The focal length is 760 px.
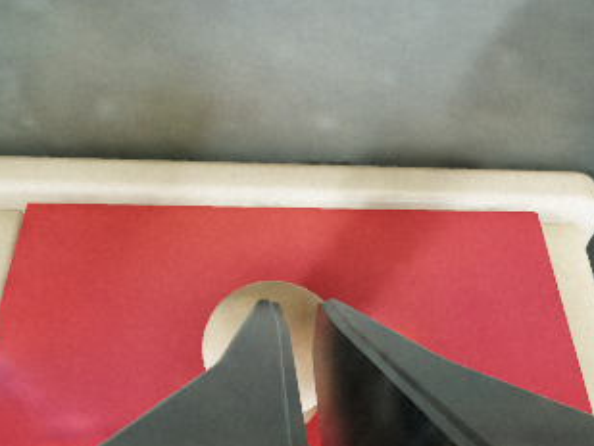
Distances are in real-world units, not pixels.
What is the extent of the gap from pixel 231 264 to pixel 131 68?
4.6cm

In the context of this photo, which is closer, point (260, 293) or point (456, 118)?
point (260, 293)

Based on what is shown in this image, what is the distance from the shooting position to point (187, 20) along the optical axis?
0.145m

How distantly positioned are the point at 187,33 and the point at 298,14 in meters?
0.022

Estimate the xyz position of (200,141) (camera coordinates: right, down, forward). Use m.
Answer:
(-0.022, -0.019, 0.172)

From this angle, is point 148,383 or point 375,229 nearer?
point 148,383

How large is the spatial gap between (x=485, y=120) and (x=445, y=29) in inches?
1.10

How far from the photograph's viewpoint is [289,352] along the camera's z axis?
7.1 cm

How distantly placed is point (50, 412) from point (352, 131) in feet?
0.281

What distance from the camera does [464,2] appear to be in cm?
14.3

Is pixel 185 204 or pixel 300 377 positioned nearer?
pixel 300 377

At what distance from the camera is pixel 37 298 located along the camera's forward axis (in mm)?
155

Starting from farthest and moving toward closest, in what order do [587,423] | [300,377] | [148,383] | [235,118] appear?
1. [235,118]
2. [148,383]
3. [300,377]
4. [587,423]

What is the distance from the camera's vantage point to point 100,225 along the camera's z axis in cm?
16.7

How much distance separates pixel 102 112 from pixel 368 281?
0.068m

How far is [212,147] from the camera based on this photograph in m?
0.174

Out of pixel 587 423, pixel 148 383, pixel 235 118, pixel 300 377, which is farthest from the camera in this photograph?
pixel 235 118

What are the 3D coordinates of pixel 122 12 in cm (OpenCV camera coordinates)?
(-3.4, -4.0, 14.3)

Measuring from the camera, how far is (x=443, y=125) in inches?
6.68

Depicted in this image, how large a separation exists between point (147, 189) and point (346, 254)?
0.153 feet

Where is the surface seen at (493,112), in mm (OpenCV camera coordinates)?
(42, -24, 167)

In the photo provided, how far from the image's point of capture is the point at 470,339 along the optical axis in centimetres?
15.5

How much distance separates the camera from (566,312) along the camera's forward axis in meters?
0.165
